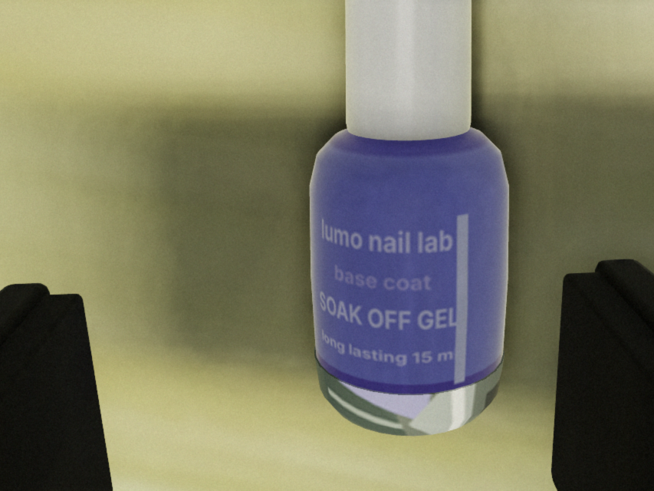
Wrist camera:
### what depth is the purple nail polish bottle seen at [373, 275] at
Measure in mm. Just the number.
102

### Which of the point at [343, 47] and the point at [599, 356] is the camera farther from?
point at [343, 47]

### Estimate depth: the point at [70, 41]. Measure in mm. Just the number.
133

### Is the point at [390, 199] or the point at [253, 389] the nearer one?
point at [390, 199]

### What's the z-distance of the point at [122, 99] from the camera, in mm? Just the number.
134

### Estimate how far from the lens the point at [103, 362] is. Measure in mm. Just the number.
153

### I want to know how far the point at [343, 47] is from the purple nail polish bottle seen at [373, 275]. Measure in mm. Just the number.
40

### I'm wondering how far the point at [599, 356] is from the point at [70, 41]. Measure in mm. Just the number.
105

